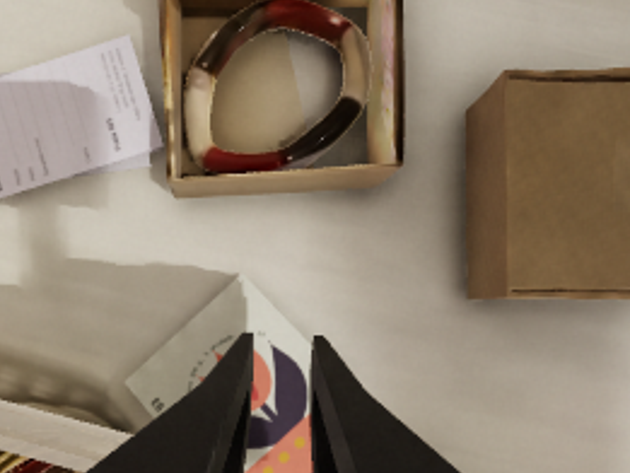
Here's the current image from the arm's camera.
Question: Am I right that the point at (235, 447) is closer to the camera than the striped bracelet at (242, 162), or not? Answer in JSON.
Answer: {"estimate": true}

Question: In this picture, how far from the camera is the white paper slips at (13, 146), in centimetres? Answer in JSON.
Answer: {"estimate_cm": 17}

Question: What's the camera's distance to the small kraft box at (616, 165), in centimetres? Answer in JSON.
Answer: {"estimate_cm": 16}

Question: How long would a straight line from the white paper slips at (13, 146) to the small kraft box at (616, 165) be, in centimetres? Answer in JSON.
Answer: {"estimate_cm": 22}

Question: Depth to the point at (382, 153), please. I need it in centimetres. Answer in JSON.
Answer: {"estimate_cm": 17}

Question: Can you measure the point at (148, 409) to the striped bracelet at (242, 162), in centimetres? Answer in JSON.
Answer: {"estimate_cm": 10}

